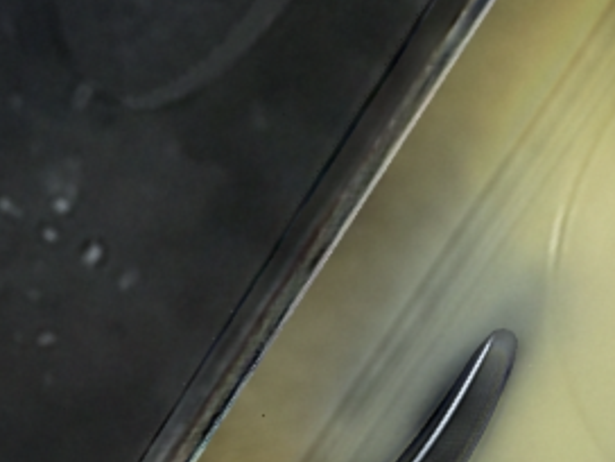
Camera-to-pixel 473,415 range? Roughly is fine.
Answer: around 49 centimetres
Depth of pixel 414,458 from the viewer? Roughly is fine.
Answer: around 49 centimetres
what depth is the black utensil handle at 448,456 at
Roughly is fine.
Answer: around 49 centimetres
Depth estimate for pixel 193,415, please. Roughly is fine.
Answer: around 35 centimetres
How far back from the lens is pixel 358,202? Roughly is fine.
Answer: around 33 centimetres
